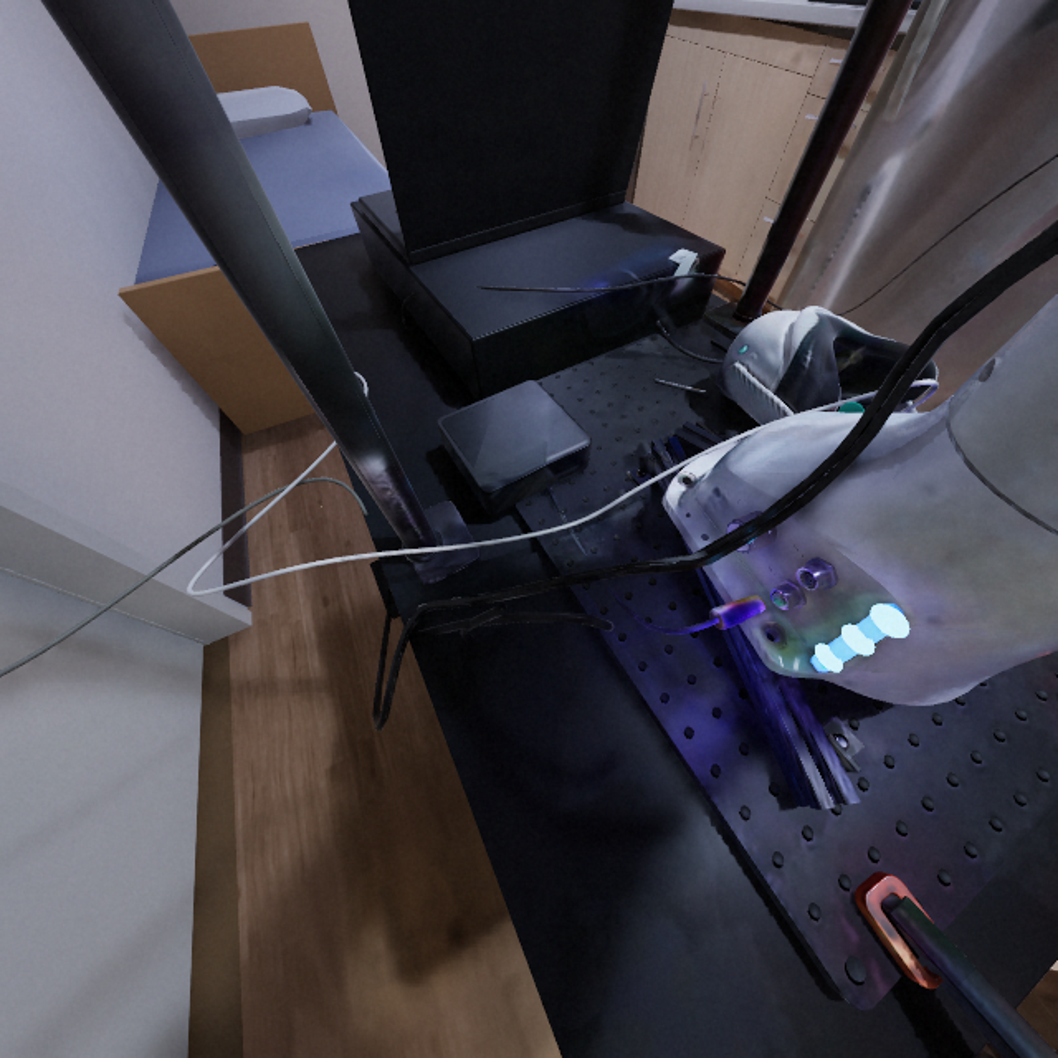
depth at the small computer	0.36 metres
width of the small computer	0.12 metres
